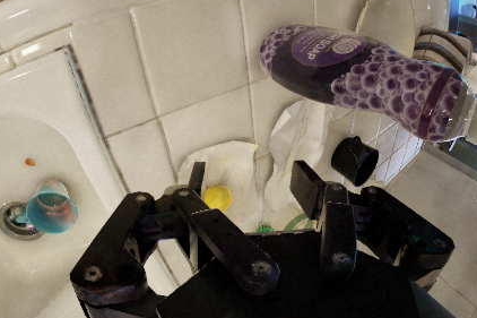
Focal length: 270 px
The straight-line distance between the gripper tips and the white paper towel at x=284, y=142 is 210 millimeters.
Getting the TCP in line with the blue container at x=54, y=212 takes 313 millimeters to the left and 205 millimeters down.
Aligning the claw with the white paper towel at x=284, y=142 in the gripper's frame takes 85 millimeters to the right and 46 millimeters down.
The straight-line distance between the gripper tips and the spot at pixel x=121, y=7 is 170 millimeters.
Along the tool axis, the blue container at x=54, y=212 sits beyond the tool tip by 236 millimeters.
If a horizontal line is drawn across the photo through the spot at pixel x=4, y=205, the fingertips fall above it.
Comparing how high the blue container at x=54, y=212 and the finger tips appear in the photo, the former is lower.
